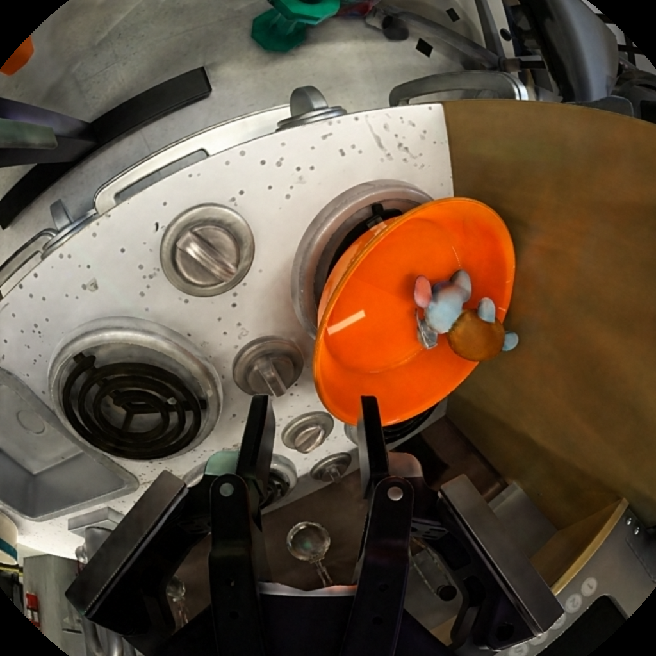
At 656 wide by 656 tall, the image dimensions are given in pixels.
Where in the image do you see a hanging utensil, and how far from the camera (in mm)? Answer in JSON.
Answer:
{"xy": [316, 541], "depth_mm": 253}

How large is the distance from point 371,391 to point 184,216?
0.168 m

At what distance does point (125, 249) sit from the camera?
0.123 meters

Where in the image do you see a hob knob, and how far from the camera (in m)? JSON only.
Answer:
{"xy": [220, 254], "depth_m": 0.139}

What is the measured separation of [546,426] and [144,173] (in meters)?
0.423

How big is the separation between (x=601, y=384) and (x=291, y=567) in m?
0.376

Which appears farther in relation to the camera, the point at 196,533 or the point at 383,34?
the point at 383,34

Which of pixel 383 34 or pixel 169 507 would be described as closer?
pixel 169 507

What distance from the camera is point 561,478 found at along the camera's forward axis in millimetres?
183

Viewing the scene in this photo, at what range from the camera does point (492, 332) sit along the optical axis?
16.8 cm

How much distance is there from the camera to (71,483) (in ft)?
0.681

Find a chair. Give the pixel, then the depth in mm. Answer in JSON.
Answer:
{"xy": [491, 56], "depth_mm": 492}

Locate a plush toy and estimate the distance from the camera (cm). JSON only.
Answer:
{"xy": [462, 325], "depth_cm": 17.5}

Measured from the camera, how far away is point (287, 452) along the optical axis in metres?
0.273

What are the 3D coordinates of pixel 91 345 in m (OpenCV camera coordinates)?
(-0.137, 0.010, 0.128)

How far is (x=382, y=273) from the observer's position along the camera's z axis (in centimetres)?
17.6

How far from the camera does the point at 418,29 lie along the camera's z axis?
497mm

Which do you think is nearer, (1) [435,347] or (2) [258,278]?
(2) [258,278]

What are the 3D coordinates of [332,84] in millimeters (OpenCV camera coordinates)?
(11, -614, 547)

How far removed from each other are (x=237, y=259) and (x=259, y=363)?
71mm

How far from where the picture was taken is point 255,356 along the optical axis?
0.189 m
